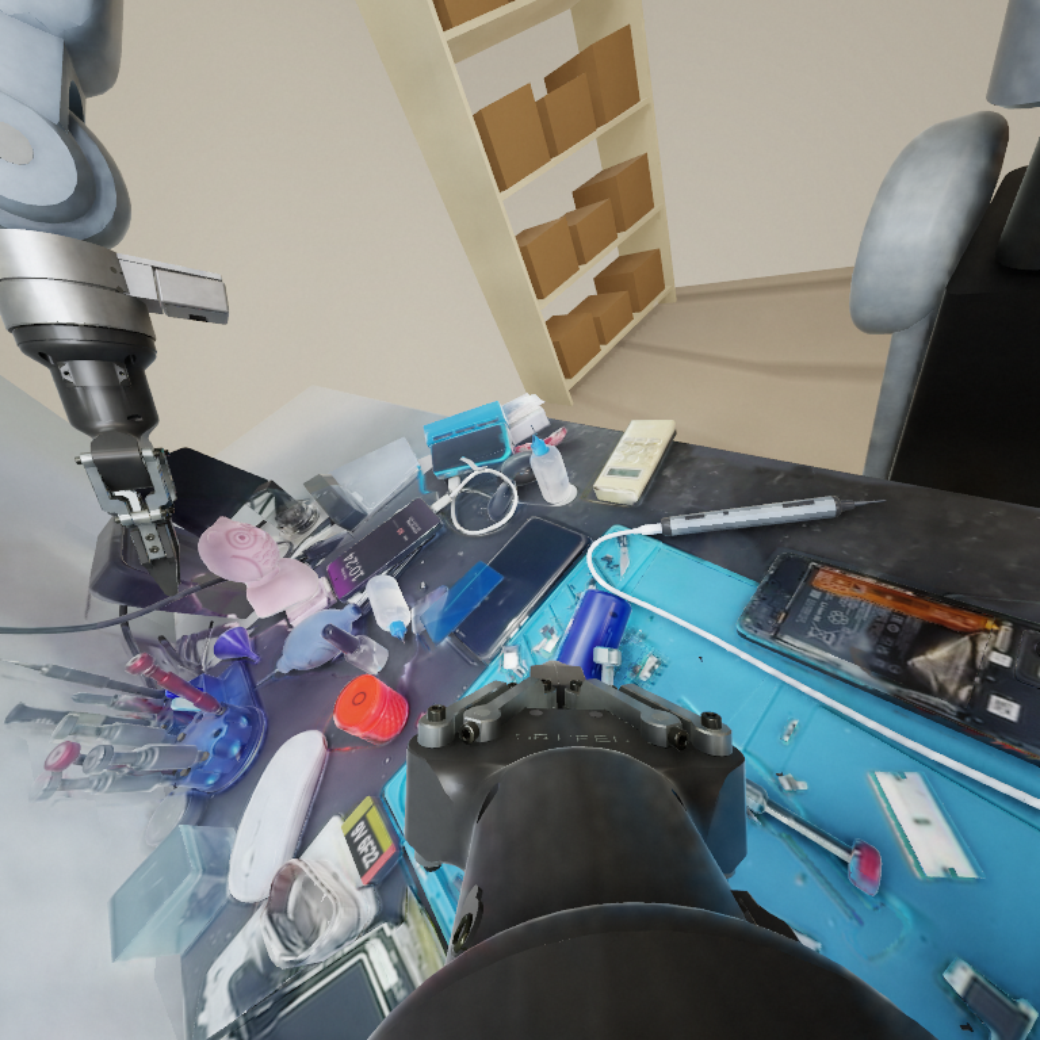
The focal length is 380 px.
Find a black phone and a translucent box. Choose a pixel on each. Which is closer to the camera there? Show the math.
Black phone: pixel (534, 551), depth ≈ 38.6 cm
Translucent box: pixel (201, 879), depth ≈ 27.4 cm
Depths: 27.4 < 38.6
Closer to the camera: translucent box
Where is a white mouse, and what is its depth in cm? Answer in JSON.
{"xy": [267, 830], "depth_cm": 29.1}
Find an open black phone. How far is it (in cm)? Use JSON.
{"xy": [868, 620], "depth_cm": 23.9}
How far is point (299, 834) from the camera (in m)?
0.298
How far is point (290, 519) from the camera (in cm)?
63.1
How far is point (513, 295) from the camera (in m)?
1.684
